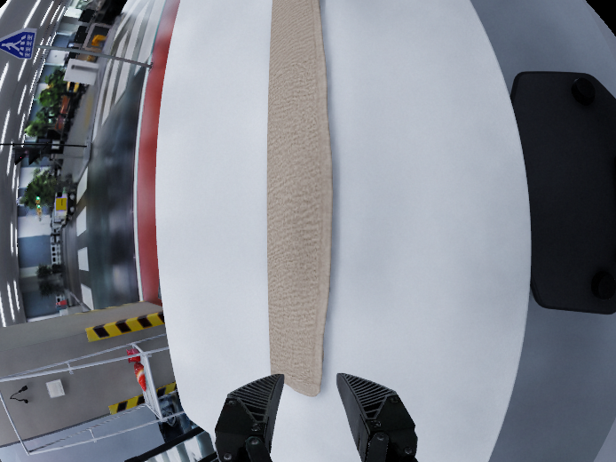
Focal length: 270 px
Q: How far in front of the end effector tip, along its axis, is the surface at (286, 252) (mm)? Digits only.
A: 121
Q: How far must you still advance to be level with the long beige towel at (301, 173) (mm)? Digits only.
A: 107
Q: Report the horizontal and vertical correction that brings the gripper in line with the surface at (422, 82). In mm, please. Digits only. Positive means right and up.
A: (108, 254)
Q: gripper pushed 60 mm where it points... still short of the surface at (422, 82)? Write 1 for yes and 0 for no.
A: 0
